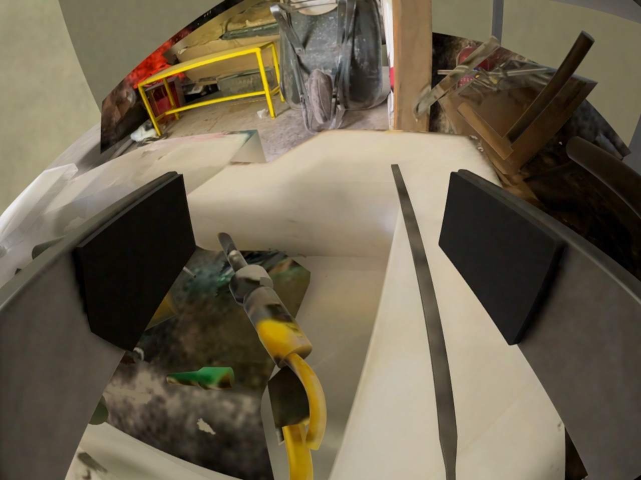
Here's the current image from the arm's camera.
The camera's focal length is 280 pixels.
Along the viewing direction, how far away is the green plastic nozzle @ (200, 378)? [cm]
Around 17.2 centimetres

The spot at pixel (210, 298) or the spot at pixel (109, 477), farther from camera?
The spot at pixel (210, 298)

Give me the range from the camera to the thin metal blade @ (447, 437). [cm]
Around 9.2 centimetres

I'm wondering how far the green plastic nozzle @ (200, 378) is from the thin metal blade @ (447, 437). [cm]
Around 16.2 centimetres

